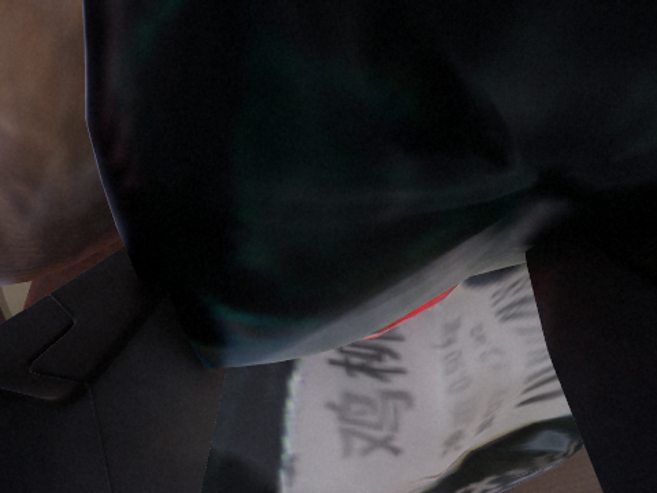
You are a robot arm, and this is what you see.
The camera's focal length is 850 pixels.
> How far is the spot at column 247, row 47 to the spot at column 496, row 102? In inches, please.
0.8 inches
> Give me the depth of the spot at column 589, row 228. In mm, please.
90 millimetres
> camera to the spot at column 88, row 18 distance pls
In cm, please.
6.4 centimetres
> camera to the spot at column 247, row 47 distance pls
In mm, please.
62 millimetres
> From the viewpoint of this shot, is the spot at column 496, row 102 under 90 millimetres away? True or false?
true
